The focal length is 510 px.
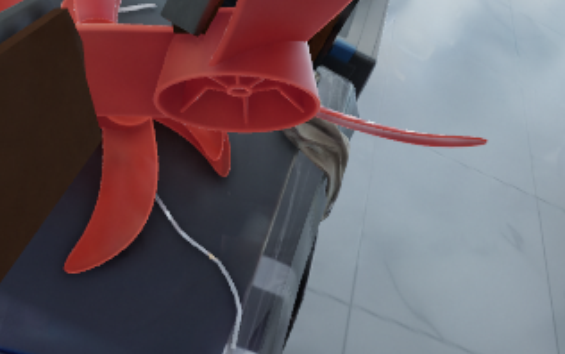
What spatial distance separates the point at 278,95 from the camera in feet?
0.89

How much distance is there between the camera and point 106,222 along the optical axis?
1.887 ft

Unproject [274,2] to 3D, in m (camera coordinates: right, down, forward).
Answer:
(-0.002, -0.063, 0.177)

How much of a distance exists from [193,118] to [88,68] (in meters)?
0.06

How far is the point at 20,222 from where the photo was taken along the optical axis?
0.07 m

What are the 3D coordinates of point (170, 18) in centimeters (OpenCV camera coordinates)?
(-4.7, -7.0, 21.8)

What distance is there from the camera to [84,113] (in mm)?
87

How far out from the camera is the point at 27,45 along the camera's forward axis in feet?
0.23

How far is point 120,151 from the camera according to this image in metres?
0.58

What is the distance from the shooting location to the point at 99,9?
629 mm

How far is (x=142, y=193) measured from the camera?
58.5cm

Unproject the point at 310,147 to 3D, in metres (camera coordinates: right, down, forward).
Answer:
(0.044, -0.050, 0.747)

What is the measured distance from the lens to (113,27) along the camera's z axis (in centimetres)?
22.8
